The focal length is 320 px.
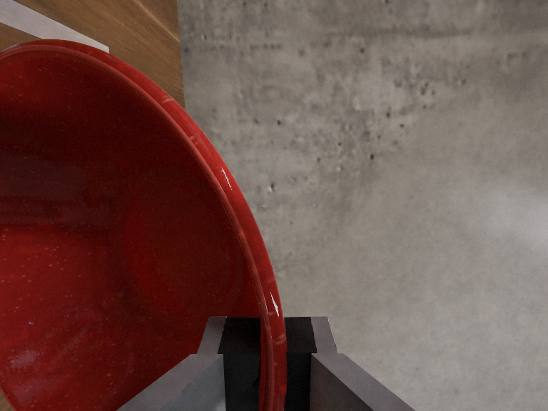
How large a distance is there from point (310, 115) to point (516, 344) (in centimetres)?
55.5

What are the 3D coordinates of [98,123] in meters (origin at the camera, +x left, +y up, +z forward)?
(0.071, 0.033, 0.130)

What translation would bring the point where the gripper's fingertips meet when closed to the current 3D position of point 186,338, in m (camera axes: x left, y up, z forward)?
(0.042, -0.027, 0.063)

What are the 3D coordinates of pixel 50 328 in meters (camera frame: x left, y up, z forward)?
(0.112, -0.061, 0.160)

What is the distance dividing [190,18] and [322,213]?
0.39 meters

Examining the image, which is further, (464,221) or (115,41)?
(464,221)

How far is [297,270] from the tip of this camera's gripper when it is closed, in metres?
0.50

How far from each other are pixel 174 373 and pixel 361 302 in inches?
22.29

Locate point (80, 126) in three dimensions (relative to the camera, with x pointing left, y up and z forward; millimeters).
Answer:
(79, 32, 132)

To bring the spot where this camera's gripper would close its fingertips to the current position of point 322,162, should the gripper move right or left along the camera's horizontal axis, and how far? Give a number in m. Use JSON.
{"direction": "right", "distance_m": 0.085}

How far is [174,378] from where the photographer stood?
0.07 m

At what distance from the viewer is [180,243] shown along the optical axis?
0.15 meters

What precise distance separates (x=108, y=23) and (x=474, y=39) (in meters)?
0.51

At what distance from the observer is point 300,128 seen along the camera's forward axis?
53.9 centimetres

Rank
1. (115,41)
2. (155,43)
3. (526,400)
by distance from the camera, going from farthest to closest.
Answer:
(526,400)
(155,43)
(115,41)

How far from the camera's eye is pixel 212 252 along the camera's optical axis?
0.14 meters

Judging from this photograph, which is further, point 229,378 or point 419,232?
point 419,232

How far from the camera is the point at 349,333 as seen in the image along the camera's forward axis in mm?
599

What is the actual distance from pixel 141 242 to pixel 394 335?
1.847 feet

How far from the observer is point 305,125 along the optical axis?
53.8 centimetres

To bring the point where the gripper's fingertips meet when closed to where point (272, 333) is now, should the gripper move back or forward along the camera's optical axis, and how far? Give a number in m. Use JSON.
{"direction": "back", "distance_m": 0.023}

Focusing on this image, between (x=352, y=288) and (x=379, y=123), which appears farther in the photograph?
(x=352, y=288)

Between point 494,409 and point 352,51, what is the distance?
2.307ft

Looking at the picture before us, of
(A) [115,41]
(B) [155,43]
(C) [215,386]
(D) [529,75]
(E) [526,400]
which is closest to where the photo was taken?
(C) [215,386]

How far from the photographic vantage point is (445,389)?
0.61 meters

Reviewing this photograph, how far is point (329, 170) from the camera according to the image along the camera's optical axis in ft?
1.80

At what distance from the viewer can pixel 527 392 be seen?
59.5cm
